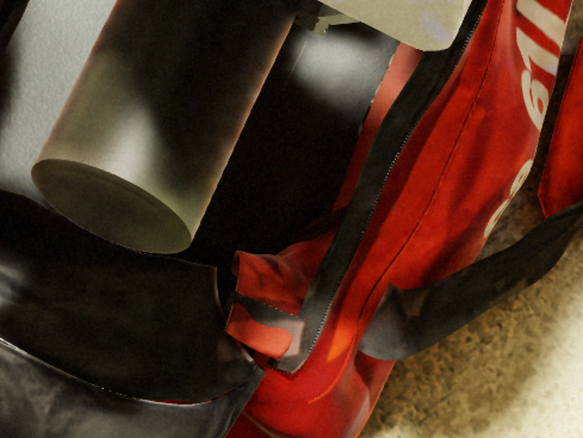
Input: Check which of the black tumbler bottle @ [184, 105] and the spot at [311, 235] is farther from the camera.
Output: The spot at [311, 235].
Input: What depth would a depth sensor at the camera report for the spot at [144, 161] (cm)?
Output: 100.6 cm.
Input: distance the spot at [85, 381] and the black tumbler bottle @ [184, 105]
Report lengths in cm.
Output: 17.0 cm.
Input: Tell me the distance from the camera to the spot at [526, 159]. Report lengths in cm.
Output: 123.9 cm.
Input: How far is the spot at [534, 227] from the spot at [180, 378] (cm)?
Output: 20.6 cm.
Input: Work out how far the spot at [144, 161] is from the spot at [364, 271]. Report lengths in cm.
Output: 20.8 cm.
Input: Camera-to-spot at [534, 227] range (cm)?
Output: 123.1 cm.
